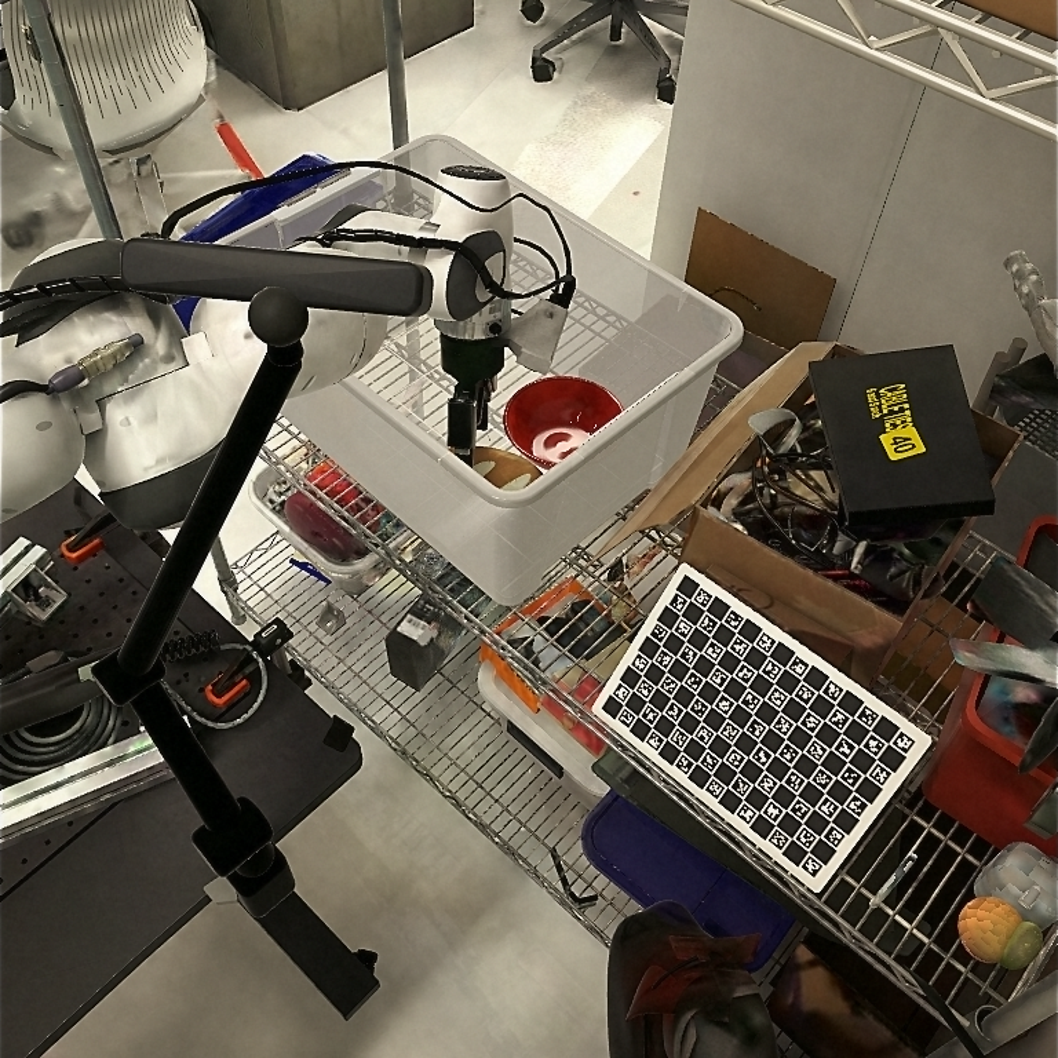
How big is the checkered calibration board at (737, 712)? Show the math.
Actual size ≈ 29.8 cm
Edges: (635, 636), (876, 816)
Apparent size = sqrt((876 - 635)^2 + (816 - 636)^2) = 301 px
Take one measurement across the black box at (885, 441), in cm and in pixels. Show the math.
Actual size ≈ 14.7 cm
Edges: (830, 456), (973, 418)
Apparent size = sqrt((973 - 830)^2 + (456 - 418)^2) = 148 px
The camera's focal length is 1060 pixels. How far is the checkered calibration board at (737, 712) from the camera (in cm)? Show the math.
Depth = focal length * actual size / apparent size = 1060 * 29.8 / 301 = 104.9 cm
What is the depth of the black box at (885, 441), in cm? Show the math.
Depth = focal length * actual size / apparent size = 1060 * 14.7 / 148 = 105.3 cm
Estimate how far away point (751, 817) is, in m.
1.087
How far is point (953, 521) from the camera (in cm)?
114.5
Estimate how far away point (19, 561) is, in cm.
116.8
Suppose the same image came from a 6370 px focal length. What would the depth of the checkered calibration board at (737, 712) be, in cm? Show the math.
Depth = focal length * actual size / apparent size = 6370 * 29.8 / 301 = 630.7 cm
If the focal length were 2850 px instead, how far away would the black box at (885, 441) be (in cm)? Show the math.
Depth = focal length * actual size / apparent size = 2850 * 14.7 / 148 = 283.1 cm
